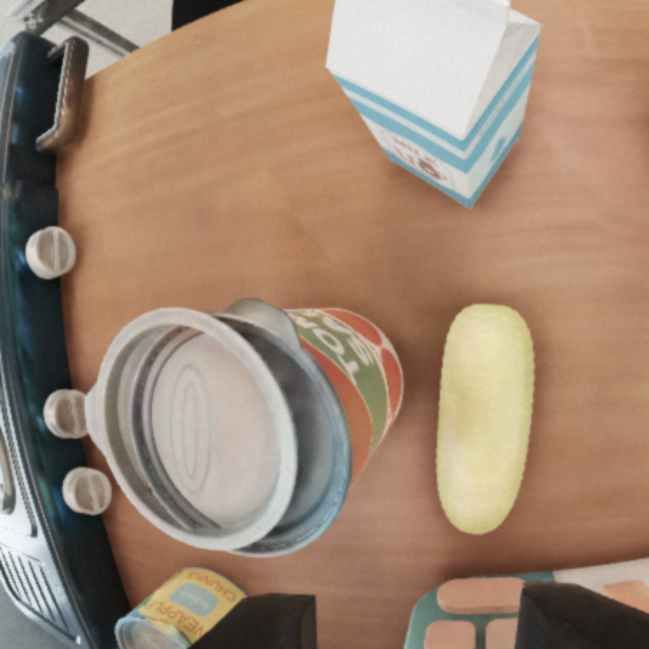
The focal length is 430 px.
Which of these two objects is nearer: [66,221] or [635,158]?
[635,158]

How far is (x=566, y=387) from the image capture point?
146mm

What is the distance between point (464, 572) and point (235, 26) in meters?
0.286

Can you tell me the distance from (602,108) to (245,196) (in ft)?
0.516

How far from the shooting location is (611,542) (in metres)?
0.140

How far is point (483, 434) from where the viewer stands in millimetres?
128

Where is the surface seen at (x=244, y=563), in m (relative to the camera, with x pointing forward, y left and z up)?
(0.201, 0.044, -0.125)

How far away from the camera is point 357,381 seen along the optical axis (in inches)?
4.29

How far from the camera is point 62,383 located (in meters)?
0.221

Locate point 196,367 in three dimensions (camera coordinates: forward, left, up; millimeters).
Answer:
(106, 32, -11)

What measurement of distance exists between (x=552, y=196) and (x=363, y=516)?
15.5 centimetres

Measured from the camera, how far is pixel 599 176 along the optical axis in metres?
0.137

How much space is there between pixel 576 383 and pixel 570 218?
0.063 m

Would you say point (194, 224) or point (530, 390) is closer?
point (530, 390)

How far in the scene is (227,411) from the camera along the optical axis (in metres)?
0.104

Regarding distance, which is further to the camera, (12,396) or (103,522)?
(103,522)

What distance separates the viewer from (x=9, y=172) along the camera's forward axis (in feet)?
0.636
